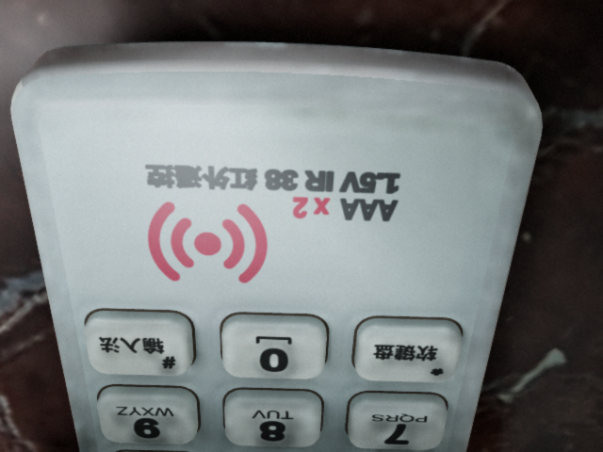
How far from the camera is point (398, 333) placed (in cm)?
6.1

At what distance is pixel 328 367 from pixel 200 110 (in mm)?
31

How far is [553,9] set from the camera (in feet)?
0.224

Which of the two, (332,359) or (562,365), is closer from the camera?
(332,359)

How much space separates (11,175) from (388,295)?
0.051 m

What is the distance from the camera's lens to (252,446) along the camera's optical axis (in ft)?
0.232

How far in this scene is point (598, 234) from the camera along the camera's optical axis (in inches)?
3.19

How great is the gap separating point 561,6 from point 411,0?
0.017 metres

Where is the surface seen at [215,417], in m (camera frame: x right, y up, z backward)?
(-0.010, -0.022, -0.068)

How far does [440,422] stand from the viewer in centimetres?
6.7

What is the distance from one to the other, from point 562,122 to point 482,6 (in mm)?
18

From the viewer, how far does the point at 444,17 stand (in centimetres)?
6.9

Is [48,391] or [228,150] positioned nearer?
[228,150]

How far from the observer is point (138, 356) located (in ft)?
0.203

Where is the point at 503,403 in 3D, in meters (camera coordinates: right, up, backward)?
(0.032, -0.028, -0.094)

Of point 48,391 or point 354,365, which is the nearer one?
point 354,365

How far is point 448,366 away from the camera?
0.063 metres
